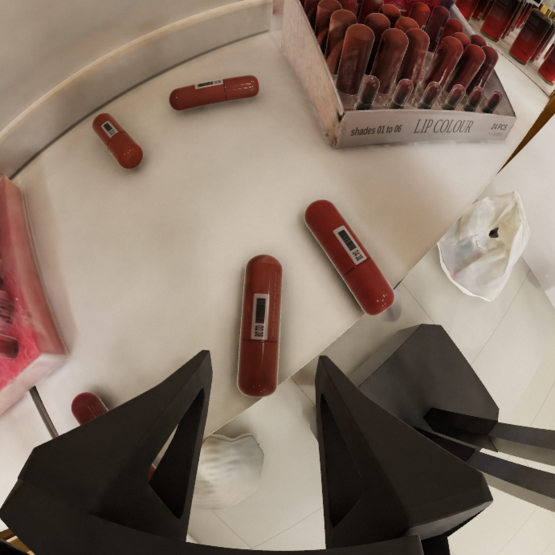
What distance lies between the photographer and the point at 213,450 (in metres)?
0.880

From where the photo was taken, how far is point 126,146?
17.8 cm

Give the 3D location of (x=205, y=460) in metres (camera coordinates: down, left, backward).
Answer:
(0.645, 0.249, -0.847)

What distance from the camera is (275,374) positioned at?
0.145 meters

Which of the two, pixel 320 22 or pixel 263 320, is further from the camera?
pixel 320 22

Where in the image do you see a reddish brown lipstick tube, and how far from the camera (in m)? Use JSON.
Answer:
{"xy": [218, 88], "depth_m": 0.201}

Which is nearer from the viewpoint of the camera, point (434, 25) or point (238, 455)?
point (434, 25)

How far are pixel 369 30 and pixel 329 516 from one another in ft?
0.870

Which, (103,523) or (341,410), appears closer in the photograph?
(103,523)

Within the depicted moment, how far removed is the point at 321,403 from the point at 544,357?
6.343 feet

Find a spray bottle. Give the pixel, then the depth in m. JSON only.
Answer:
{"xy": [492, 30], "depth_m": 0.306}

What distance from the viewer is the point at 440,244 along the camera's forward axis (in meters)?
1.180

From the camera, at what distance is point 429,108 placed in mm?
193

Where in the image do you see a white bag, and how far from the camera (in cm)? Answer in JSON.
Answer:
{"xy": [467, 244], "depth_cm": 111.5}

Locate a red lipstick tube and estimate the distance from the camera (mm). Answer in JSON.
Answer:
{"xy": [269, 274], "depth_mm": 154}

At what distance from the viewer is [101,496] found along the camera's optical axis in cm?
3.1

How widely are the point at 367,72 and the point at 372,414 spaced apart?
0.888 ft

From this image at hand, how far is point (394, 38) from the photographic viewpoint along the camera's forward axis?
0.481 feet

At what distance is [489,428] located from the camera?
0.523m

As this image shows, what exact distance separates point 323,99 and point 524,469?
2.307 ft

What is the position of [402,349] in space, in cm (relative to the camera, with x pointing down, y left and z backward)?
(25.3, -43.6, -91.5)
